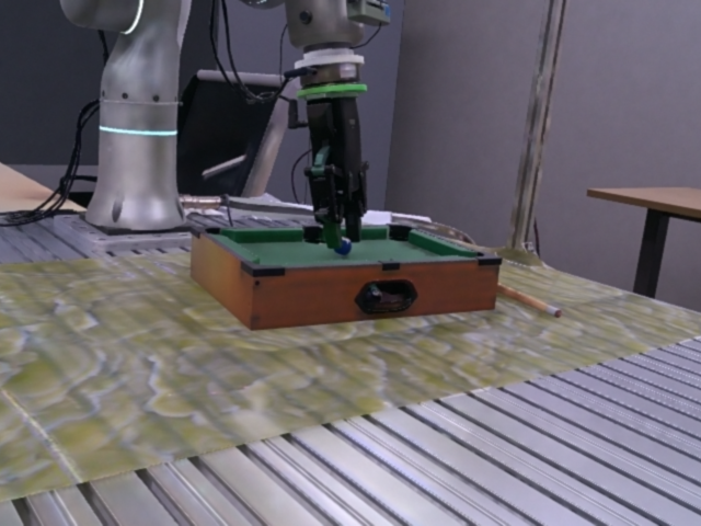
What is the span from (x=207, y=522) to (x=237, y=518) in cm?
1.9

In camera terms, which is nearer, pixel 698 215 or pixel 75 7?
pixel 75 7

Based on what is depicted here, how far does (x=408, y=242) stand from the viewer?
112.0 centimetres

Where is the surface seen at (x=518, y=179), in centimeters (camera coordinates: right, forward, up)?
(29.2, 129.0, 14.5)

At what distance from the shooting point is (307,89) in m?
0.93

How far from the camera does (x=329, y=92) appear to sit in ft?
3.03

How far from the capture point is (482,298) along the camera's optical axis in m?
0.98

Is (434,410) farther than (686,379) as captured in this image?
No

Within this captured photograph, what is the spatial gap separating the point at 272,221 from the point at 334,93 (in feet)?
1.93

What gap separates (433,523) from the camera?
0.48 meters

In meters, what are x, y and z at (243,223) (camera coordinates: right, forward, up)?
(-0.209, 1.446, 0.078)

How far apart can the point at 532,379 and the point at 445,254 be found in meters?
0.32

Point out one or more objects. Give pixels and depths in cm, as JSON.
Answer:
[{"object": "mini pool table", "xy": [246, 276], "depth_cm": 82.7}, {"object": "wooden cue stick", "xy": [517, 296], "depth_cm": 103.7}]

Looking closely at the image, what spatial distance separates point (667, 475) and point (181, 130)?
1.80 m

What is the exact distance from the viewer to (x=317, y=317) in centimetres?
86.0

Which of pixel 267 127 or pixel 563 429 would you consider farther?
pixel 267 127

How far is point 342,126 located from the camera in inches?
36.80

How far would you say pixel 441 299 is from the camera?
37.21 inches
